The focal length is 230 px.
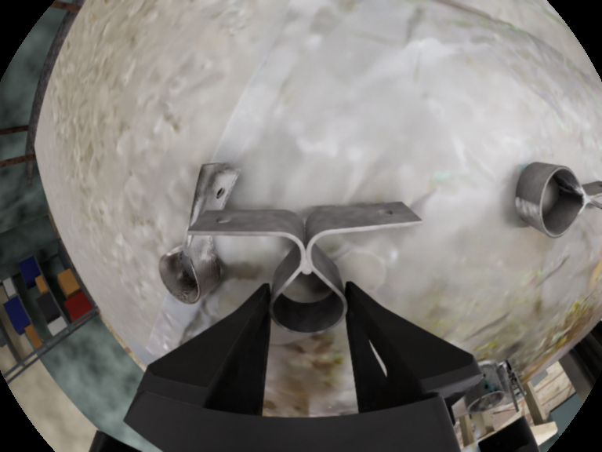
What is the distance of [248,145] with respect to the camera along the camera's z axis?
0.387ft

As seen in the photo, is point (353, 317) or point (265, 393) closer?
point (353, 317)

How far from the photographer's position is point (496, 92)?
0.075 metres

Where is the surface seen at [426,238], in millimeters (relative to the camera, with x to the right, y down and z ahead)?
(66, 7, 109)

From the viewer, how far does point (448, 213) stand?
10.2cm

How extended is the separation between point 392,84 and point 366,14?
44mm

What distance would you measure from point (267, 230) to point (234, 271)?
72 millimetres

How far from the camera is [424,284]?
0.116 m

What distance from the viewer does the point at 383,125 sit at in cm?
9.8

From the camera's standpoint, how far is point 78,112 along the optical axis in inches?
5.94

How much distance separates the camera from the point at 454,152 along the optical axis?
9.2 cm

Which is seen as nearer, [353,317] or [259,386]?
[259,386]

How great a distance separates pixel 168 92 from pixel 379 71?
0.432 ft

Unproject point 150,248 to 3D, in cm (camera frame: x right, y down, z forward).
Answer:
(-12.5, 1.9, 16.3)

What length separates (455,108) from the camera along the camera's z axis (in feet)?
0.281

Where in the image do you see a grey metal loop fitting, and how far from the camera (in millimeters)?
(201,264), 129 millimeters

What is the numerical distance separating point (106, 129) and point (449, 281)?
0.957 feet
